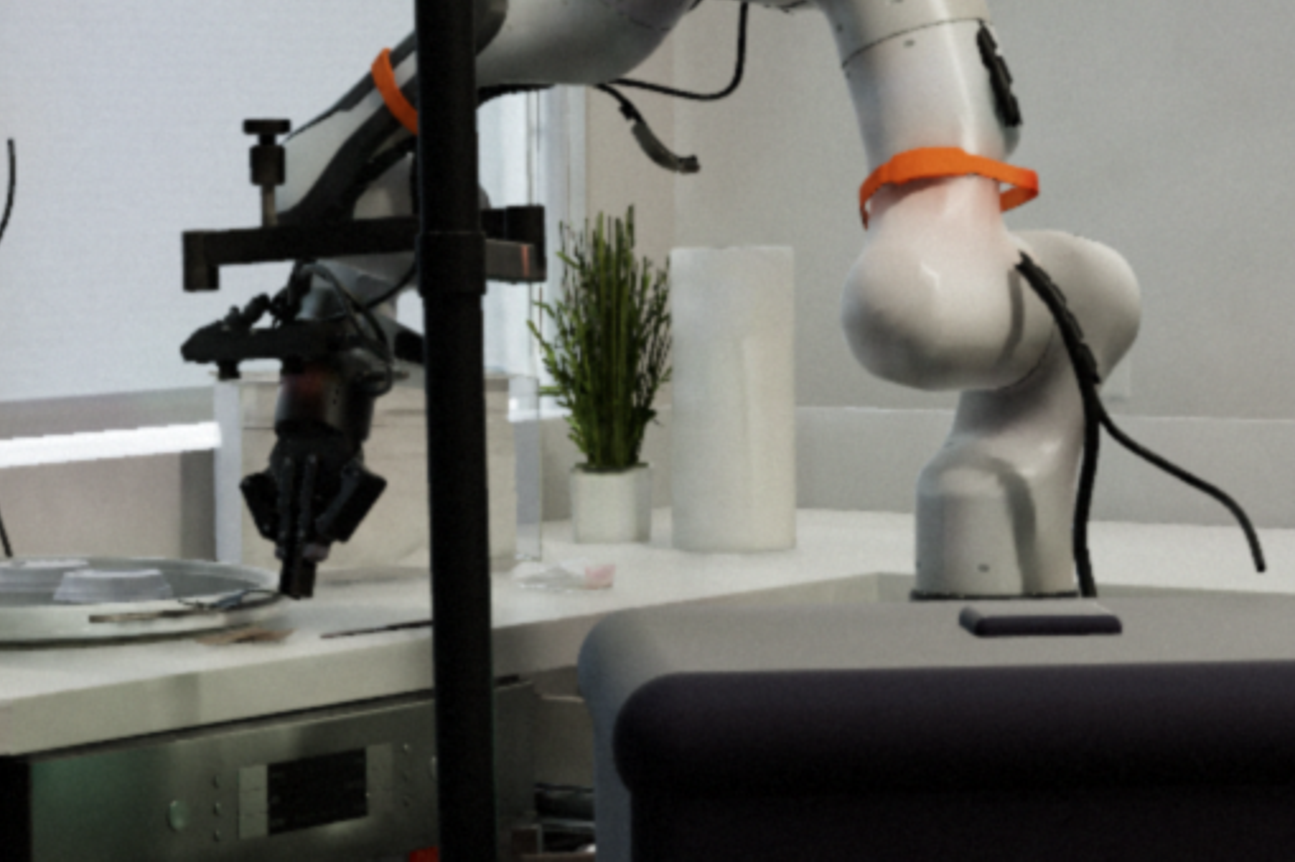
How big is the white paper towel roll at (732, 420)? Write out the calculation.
Actual size ≈ 27.9 cm
Endpoints: (731, 246), (734, 553)
Size in the image = √((734 - 731)² + (553 - 246)²) = 307 px
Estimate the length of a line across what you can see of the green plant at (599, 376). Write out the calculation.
Actual size ≈ 31.1 cm
Endpoints: (599, 211), (599, 544)
Size in the image = 544 - 211 = 333 px
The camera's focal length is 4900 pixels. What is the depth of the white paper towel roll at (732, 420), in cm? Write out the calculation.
Depth = focal length · actual size / size in the image = 4900 · 27.9 / 307 = 445.3 cm
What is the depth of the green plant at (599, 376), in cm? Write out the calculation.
Depth = focal length · actual size / size in the image = 4900 · 31.1 / 333 = 457.6 cm
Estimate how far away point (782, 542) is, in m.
4.46
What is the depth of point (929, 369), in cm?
329.3
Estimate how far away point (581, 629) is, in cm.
389.8
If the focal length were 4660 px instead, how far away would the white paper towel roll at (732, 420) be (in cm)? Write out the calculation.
Depth = focal length · actual size / size in the image = 4660 · 27.9 / 307 = 423.5 cm
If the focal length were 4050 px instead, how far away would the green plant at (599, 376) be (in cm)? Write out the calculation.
Depth = focal length · actual size / size in the image = 4050 · 31.1 / 333 = 378.2 cm
